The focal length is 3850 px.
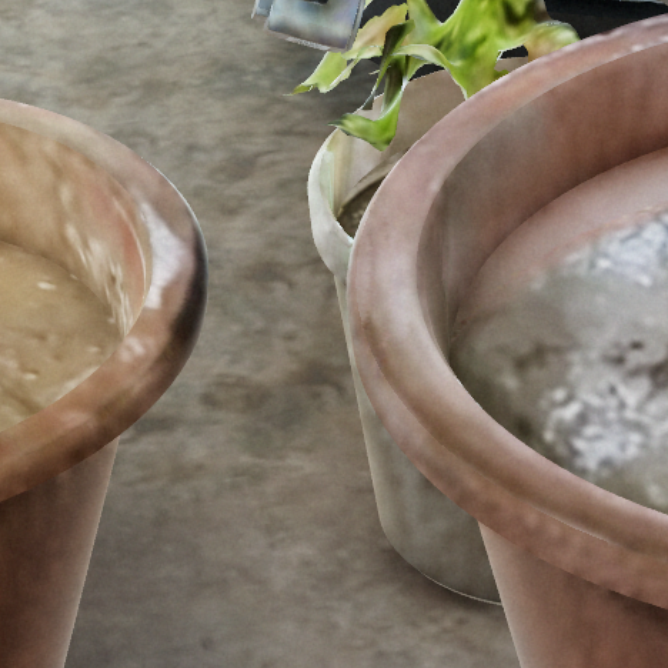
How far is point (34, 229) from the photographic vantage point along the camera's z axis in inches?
44.51

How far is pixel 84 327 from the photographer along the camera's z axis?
1099mm

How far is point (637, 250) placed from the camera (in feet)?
3.216

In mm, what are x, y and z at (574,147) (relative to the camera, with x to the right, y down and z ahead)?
(63, -49, 1004)

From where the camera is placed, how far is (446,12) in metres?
1.328

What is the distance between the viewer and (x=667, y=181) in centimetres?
100.7

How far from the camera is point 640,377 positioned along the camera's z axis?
93.3cm

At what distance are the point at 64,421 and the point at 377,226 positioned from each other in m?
0.110

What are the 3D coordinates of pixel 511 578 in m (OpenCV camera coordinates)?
(0.042, 0.058, 0.921)

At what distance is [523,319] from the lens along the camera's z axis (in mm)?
957

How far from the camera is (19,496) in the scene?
102.2 centimetres

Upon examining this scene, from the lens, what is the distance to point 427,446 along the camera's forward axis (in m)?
0.872

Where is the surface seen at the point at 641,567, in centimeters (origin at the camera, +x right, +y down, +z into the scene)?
(6.6, 5.0, 83.1)
